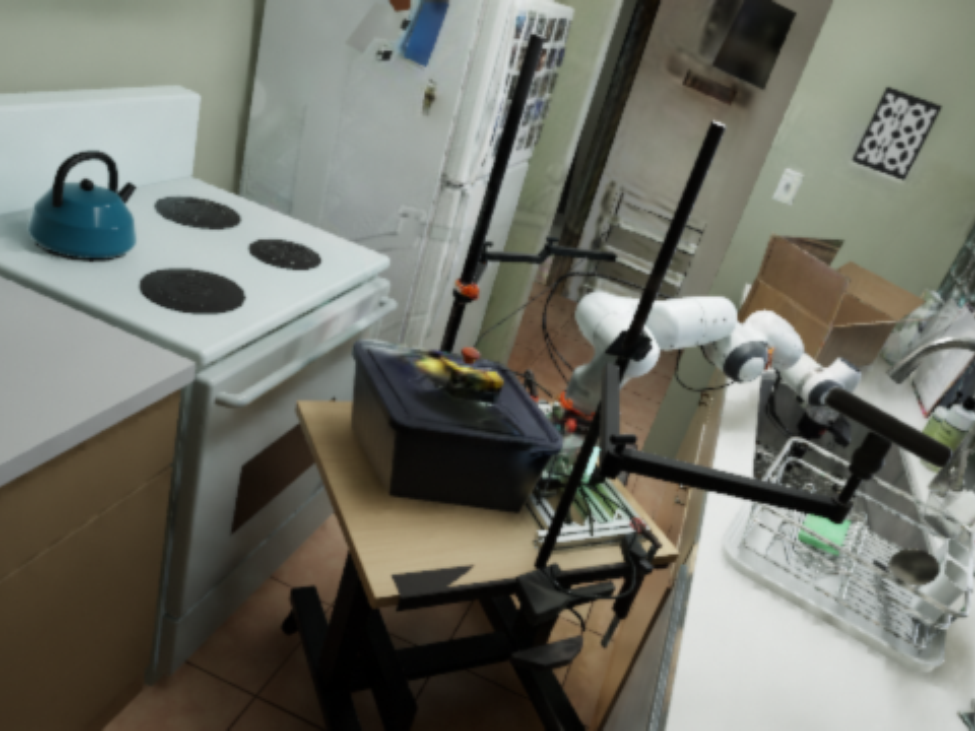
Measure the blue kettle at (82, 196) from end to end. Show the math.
True size ≈ 20.6 cm
Endpoints: (82, 152), (82, 257)
Size in pixels = 257 - 152 = 105 px
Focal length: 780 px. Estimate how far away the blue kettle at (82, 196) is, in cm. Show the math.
Distance from the camera = focal length × true size / size in pixels = 780 × 20.6 / 105 = 153.0 cm
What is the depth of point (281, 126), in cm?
241.0
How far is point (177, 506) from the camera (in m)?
1.60
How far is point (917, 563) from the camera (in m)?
1.20
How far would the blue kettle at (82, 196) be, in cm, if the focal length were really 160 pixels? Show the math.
Distance from the camera = focal length × true size / size in pixels = 160 × 20.6 / 105 = 31.4 cm
